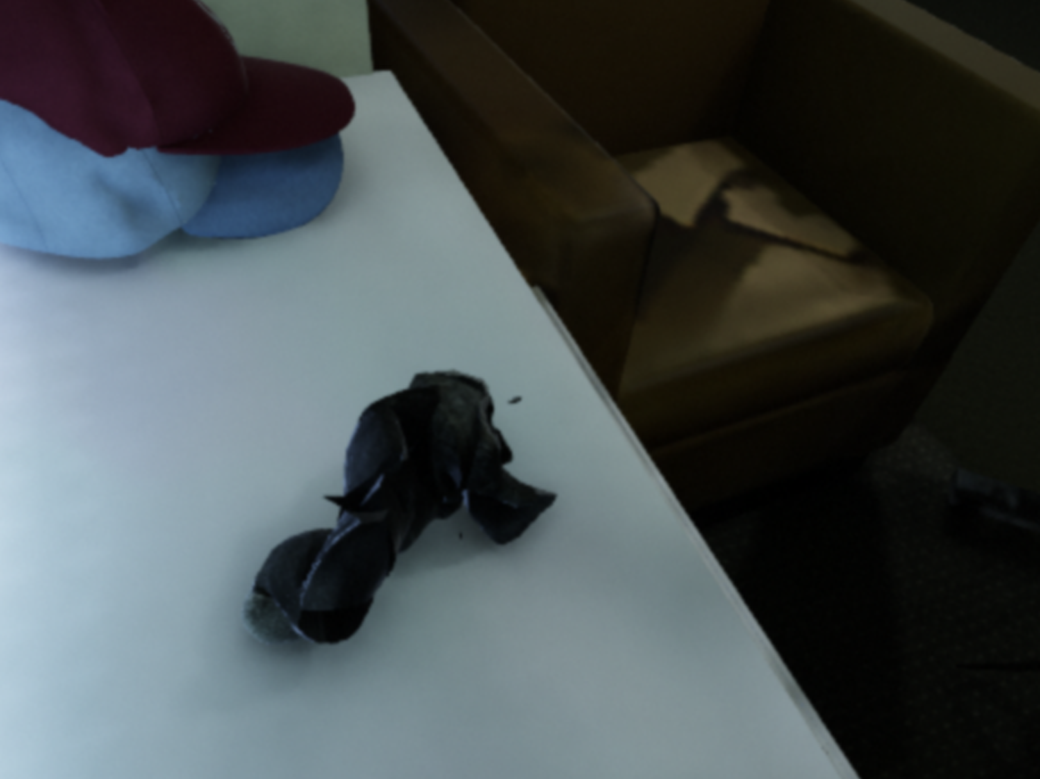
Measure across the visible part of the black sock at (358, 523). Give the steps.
True size ≈ 13.1 cm
Endpoints: (246, 595), (500, 434)
Apparent size = √((500 - 246)² + (595 - 434)²) = 301 px
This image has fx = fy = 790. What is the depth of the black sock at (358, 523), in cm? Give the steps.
Depth = focal length · true size / apparent size = 790 · 13.1 / 301 = 34.4 cm
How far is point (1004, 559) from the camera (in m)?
1.38
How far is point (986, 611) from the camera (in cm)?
130.9
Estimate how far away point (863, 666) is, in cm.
122.8
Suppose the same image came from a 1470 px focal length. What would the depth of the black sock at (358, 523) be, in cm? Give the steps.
Depth = focal length · true size / apparent size = 1470 · 13.1 / 301 = 64.0 cm
